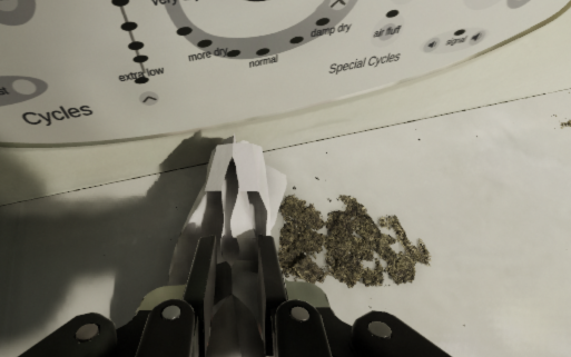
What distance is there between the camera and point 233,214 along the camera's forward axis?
0.12 metres

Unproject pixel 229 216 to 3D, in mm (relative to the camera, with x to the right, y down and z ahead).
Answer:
(-26, 16, 125)

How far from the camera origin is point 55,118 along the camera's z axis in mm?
121

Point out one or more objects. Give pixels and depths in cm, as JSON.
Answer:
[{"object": "spilled debris", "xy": [399, 273], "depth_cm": 17.8}]

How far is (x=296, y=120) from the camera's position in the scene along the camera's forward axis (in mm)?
179

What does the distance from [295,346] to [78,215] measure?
0.16m

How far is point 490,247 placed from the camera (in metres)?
0.19

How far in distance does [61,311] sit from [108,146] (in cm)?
9.2

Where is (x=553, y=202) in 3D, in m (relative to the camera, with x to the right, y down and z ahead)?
(0.162, 0.012, 0.210)

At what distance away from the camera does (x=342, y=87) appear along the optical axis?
17.0 cm

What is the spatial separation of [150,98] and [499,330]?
0.718ft

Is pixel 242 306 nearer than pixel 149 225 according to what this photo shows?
Yes

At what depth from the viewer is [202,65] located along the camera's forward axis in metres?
0.13

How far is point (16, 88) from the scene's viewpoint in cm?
10.5

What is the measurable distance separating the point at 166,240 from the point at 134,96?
85 mm

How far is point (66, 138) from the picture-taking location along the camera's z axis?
0.433 ft

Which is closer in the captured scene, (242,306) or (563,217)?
(242,306)

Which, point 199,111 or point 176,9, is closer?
point 176,9
